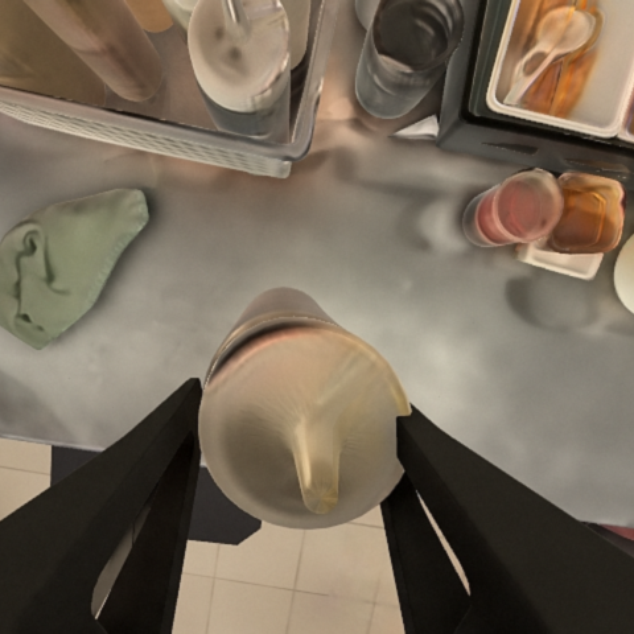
Okay, and how long is the green cloth located at <74, 251>? Answer: around 14.7 centimetres
how wide the squeeze bottle located at <272, 418> is? Answer: roughly 5.2 centimetres
Seen from the camera, which is farther off, the small red sauce cup located at <521, 211> or the squeeze bottle located at <272, 418>? Answer: That would be the small red sauce cup.
